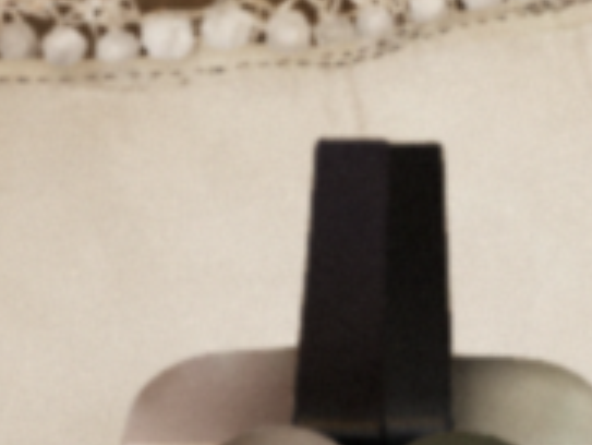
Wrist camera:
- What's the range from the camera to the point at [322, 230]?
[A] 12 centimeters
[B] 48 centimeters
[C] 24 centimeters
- [A] 12 centimeters
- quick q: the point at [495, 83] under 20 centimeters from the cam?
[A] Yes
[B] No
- [B] No
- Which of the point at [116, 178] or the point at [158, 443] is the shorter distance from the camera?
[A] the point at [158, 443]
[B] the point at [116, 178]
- [A] the point at [158, 443]
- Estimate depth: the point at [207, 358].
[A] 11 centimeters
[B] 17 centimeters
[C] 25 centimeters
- [A] 11 centimeters
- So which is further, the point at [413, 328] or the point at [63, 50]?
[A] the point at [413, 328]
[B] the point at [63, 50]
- [B] the point at [63, 50]
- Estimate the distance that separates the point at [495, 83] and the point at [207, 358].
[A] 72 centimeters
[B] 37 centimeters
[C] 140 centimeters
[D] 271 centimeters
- [B] 37 centimeters
